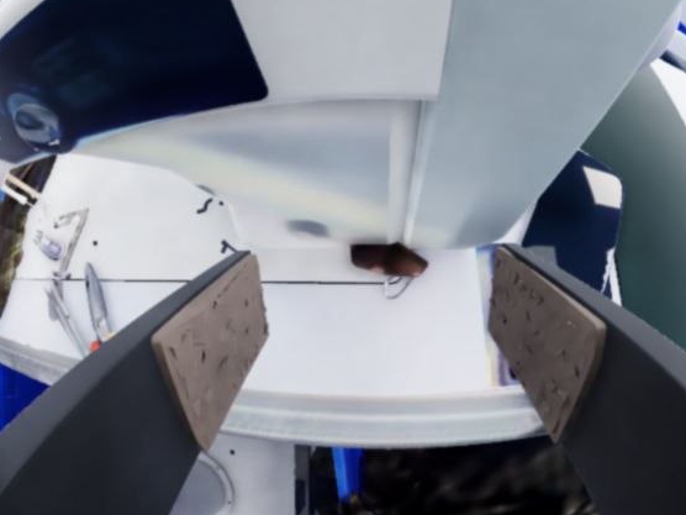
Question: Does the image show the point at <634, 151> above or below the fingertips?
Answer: In the image, the point at <634, 151> is above the fingertips.

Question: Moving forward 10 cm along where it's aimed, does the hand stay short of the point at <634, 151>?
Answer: Yes.

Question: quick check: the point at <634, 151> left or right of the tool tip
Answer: Relative to my fingers, the point at <634, 151> is on my right.

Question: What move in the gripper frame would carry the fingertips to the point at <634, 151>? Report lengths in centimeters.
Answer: Using the gripper's own axes, the move from the fingertips to the point at <634, 151> is 29.0 cm right, 7.9 cm up and 21.2 cm forward.

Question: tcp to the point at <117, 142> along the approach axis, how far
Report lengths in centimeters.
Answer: Measured along the approach axis, the fingertips are short of the point at <117, 142> by 3.9 cm.

